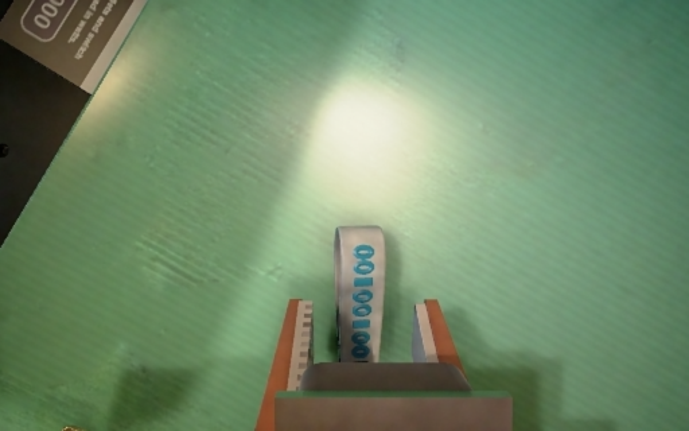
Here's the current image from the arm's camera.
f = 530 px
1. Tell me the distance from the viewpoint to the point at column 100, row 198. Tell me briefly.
About 18 centimetres from the camera.
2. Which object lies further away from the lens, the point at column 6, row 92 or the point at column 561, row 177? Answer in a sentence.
The point at column 6, row 92 is more distant.
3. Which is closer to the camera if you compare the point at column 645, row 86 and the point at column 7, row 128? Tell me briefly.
The point at column 645, row 86, it seems.
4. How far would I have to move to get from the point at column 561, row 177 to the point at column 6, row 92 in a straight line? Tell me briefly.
Around 50 centimetres, point to point.
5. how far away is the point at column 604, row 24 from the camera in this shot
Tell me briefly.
Somewhere near 18 centimetres.
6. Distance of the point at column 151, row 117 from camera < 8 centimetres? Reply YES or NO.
NO
